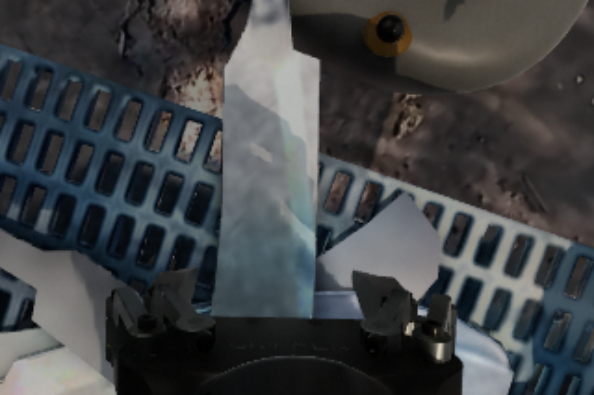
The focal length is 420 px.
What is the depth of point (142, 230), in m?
0.266
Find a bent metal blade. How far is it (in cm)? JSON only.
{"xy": [279, 262], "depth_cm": 25.3}
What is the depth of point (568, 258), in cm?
26.1
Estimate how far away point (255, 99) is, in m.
0.258
